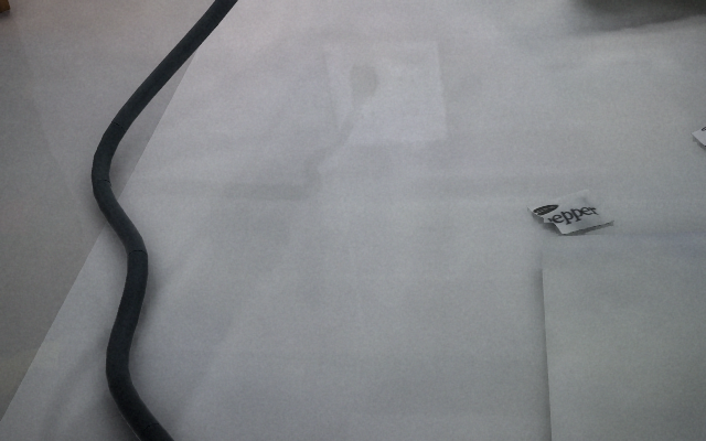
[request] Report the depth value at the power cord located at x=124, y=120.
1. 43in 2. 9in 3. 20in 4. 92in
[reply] 3.
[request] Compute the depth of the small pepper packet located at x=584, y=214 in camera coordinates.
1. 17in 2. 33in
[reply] 1.
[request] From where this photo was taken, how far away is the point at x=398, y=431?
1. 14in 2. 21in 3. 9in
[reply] 1.
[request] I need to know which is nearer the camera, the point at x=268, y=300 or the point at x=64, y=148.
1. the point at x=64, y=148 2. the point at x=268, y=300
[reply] 2.
